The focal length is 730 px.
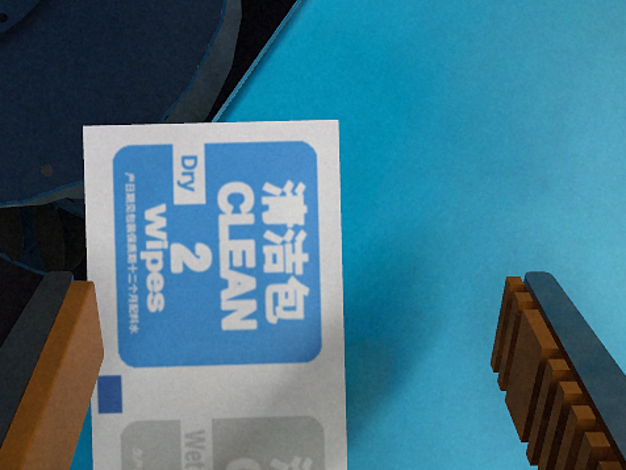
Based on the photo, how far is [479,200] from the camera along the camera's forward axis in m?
0.13

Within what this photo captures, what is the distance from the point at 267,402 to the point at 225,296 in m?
0.02

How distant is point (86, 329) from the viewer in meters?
0.10

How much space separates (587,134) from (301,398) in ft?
0.23

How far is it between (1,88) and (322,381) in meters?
0.64

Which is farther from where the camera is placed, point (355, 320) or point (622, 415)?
point (355, 320)

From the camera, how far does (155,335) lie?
0.13 meters

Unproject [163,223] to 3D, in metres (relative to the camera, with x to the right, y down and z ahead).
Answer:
(-0.026, -0.002, 0.127)

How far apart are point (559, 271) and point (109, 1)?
2.091 ft

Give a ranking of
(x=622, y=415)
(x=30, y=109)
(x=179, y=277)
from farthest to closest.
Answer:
(x=30, y=109), (x=179, y=277), (x=622, y=415)

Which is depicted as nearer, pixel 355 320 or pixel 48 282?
pixel 48 282

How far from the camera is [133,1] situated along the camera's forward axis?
0.68 m

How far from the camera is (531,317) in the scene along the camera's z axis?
0.10 m

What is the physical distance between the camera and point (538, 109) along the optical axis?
13.2cm

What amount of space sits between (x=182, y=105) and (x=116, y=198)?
0.61m

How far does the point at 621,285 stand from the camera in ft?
0.44

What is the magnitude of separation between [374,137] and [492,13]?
0.03 m

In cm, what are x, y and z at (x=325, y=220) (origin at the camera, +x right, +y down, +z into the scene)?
(0.2, -0.3, 13.0)

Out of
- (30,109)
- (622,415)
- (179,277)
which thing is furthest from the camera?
(30,109)

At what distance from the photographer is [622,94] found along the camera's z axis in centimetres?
13.3

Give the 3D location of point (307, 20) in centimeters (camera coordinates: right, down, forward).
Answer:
(-0.1, -3.8, 12.9)

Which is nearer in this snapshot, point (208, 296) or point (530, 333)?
point (530, 333)

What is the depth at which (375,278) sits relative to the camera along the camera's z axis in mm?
131
